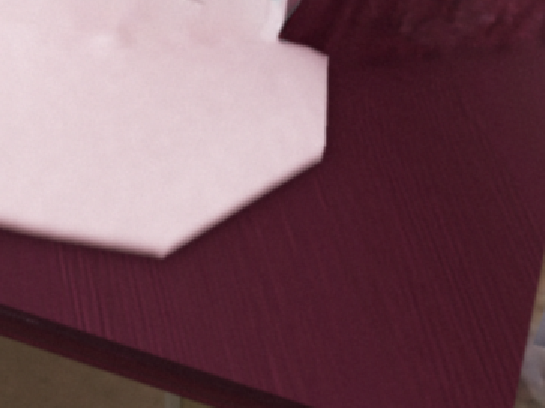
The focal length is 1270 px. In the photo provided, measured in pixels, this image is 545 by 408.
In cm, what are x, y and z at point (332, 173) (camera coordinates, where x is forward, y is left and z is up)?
(67.4, -3.1, 1.6)

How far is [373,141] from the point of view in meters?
0.69

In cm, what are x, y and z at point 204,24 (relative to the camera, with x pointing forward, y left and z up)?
(71.6, 3.8, 10.0)

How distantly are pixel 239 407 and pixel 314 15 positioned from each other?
9.93 inches

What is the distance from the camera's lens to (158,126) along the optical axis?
0.66m

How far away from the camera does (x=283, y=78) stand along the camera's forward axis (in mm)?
693

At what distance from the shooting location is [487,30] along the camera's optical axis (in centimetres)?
74.8

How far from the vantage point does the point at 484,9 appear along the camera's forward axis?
75.9 cm

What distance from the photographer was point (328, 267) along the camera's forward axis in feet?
2.09

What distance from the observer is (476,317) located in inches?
24.55

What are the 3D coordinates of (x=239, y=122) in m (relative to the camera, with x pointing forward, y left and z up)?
(0.670, 0.017, 0.043)

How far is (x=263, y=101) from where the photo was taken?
2.232 ft

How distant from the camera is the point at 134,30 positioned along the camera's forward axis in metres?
0.71
